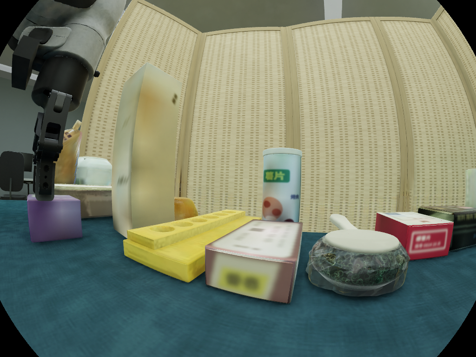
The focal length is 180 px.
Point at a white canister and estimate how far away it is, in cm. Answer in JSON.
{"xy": [287, 191], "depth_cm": 23.1}
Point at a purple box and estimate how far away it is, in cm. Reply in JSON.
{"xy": [41, 214], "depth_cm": 10.9}
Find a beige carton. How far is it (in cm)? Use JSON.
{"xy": [150, 164], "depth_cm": 20.0}
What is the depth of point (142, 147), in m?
0.188
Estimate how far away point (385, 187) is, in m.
0.557
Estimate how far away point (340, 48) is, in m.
0.640
